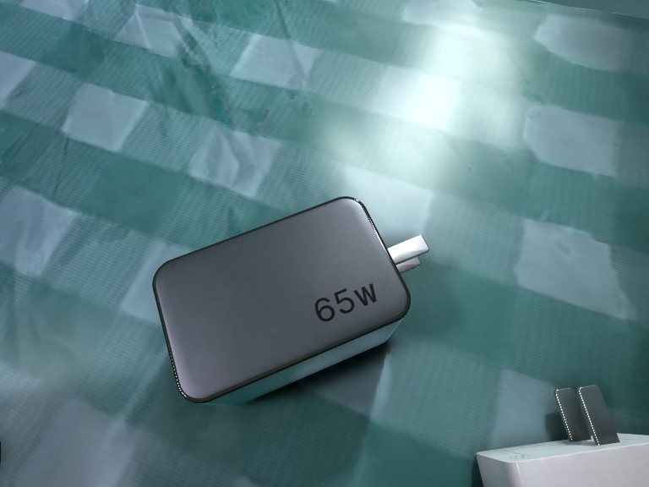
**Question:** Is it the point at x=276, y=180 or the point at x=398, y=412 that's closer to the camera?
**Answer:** the point at x=398, y=412

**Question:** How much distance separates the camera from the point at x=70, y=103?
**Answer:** 7.3 inches

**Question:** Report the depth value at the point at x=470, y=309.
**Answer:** 5.6 inches

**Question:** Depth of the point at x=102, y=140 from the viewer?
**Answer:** 6.9 inches

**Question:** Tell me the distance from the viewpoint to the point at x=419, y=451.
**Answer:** 4.9 inches

